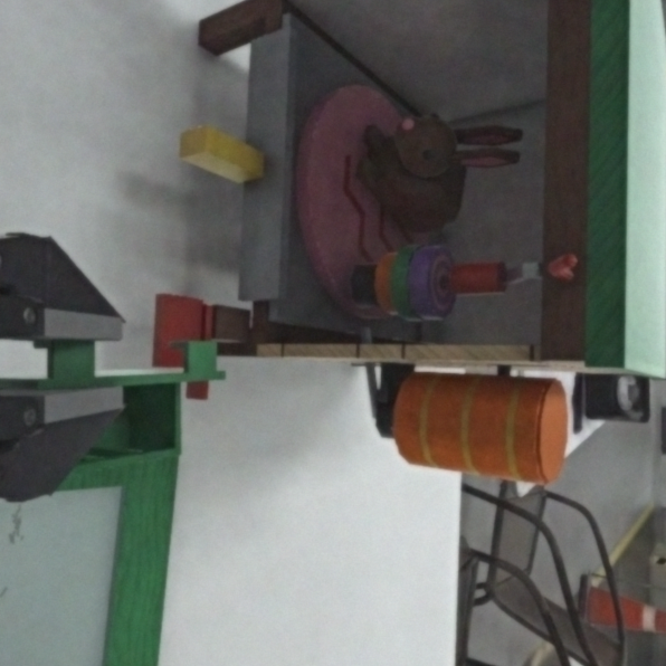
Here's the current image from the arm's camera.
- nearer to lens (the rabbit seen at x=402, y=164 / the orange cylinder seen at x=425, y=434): orange cylinder
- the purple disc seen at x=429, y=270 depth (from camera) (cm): 26.6
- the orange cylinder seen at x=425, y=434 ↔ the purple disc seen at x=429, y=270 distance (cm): 7.4
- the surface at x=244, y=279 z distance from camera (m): 0.285
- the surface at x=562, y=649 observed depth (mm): 1445
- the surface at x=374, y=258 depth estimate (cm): 33.3
